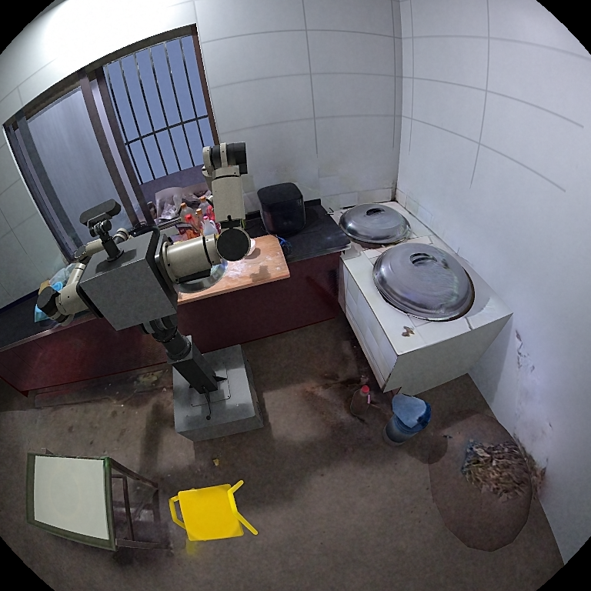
Tell me the distance from the camera to the bag at (165, 201).
A. 10 ft
B. 2 ft
C. 5 ft
D. 3 ft
Answer:
C.
The blue drum at (407, 421) nearer to the lens than the big bottle at (365, 396)?
A. Yes
B. No
Answer:
A.
Hey, which is nearer the camera, the steel pot lid at (374, 225) or the yellow stool at (208, 511)?
A. the yellow stool
B. the steel pot lid
Answer:
A.
